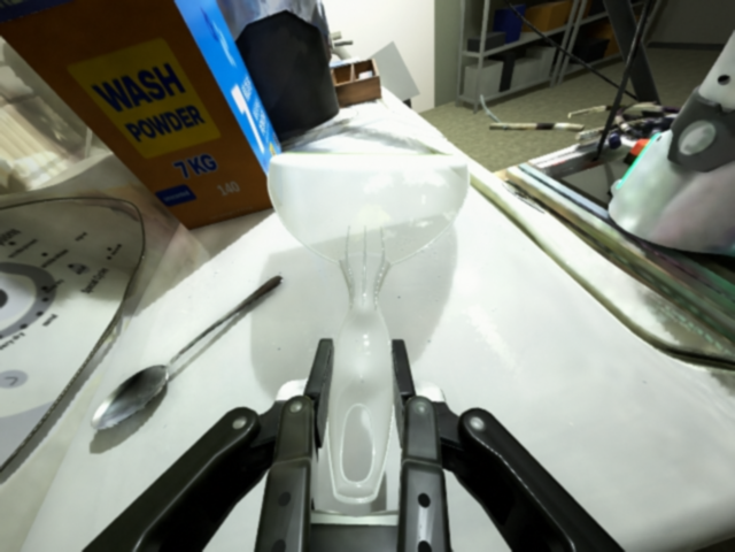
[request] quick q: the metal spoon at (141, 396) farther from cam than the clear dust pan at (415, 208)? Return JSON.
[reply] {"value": true}
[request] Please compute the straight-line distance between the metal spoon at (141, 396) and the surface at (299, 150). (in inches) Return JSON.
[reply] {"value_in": 20.1}
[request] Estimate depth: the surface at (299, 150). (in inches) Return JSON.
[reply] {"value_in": 21.5}
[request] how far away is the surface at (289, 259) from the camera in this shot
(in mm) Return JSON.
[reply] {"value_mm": 300}
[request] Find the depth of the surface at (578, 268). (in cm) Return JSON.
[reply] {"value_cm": 23.3}
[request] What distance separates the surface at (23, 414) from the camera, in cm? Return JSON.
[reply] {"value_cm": 18.2}
